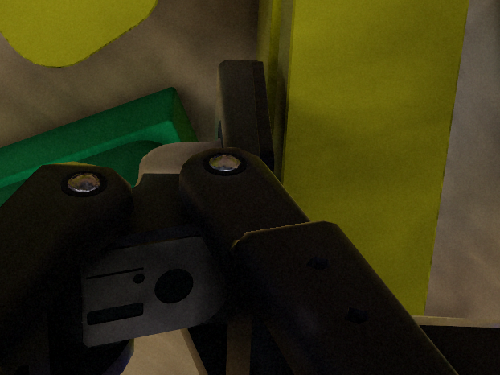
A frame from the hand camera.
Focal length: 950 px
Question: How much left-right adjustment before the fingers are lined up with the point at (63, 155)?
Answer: 6.5 centimeters left.

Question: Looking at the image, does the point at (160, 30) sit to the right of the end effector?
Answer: Nope.

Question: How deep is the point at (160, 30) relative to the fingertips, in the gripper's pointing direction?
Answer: Roughly 4.5 centimeters.

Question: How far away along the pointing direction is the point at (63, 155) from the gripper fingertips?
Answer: Roughly 2.6 centimeters.

